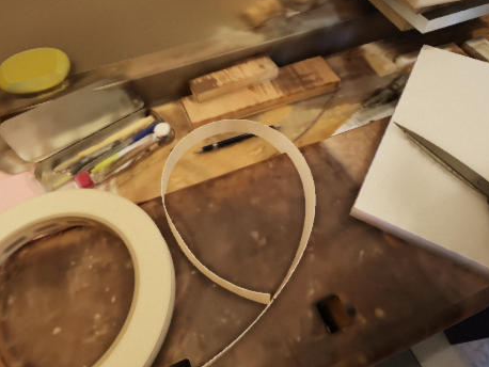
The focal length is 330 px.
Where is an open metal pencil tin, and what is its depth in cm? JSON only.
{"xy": [82, 107], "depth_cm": 44.5}
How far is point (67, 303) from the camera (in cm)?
29.9
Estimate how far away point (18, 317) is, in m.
0.293
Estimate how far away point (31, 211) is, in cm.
32.5
